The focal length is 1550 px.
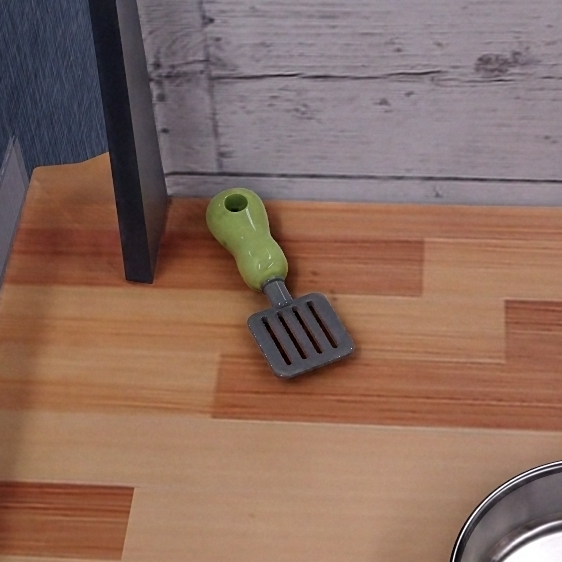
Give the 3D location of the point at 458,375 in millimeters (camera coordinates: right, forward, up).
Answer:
(65, 563, -34)

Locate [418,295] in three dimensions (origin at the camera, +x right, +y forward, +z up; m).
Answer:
(0.052, 0.590, -0.006)

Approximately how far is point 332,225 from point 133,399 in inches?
4.41

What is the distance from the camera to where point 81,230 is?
2.047 feet

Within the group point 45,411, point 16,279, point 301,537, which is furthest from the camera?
point 16,279

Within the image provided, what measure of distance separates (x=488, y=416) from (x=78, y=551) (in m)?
0.151

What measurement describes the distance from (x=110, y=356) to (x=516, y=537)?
0.167m

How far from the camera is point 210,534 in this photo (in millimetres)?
524

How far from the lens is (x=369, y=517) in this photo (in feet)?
1.721

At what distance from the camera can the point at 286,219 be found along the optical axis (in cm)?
62.1

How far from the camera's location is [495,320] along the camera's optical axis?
57.9 centimetres

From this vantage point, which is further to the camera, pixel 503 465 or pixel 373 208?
pixel 373 208

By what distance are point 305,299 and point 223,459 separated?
0.241 ft

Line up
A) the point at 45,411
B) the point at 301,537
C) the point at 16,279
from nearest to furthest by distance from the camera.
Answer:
the point at 301,537 < the point at 45,411 < the point at 16,279

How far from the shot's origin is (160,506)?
1.748ft

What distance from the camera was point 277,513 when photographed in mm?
528

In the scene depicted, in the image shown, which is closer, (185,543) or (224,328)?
(185,543)

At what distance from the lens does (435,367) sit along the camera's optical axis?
566 mm

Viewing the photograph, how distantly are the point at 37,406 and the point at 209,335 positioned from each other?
0.227ft

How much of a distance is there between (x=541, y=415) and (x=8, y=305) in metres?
0.208

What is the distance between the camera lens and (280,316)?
22.90 inches

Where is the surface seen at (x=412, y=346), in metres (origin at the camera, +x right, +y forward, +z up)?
(0.049, 0.573, -0.024)

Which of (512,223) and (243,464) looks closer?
(243,464)
